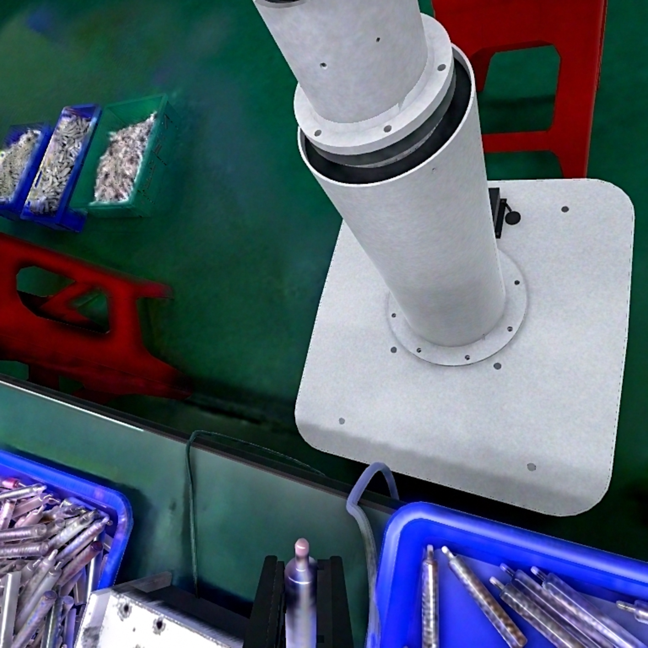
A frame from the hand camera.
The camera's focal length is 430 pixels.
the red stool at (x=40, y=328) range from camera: 1.0 m
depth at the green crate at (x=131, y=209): 1.7 m
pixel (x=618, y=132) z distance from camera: 1.1 m
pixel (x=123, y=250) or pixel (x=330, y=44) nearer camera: pixel (x=330, y=44)
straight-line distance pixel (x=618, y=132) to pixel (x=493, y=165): 0.3 m
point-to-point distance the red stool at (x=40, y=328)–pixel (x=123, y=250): 0.8 m
